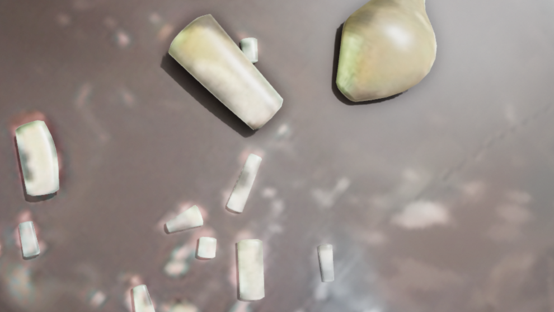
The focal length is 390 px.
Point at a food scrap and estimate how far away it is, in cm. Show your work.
Location: (392, 43)
Endpoints: (340, 43), (433, 30)
Apparent size = √((433 - 340)² + (43 - 30)²) = 94 px
Physical size ≈ 2.6 cm
Distance from the camera = focal length × physical size / apparent size = 390 × 2.6 / 94 = 10.8 cm
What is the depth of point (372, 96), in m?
0.109
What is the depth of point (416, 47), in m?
0.106
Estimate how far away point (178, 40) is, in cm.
10.5
